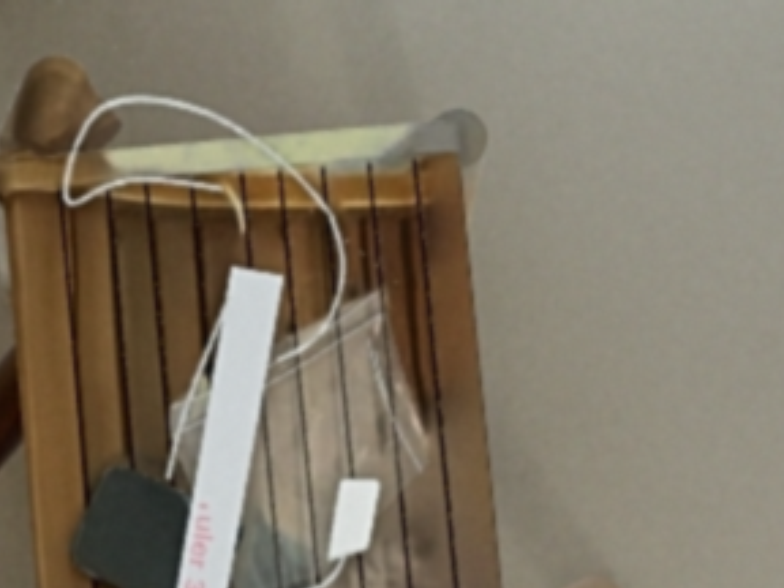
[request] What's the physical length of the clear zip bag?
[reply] 0.7 feet
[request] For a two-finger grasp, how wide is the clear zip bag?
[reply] 0.4 feet
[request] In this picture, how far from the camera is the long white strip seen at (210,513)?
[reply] 14.5 feet
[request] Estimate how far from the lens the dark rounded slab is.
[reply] 14.5 feet
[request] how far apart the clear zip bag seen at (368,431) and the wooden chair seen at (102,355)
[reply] 0.7 feet
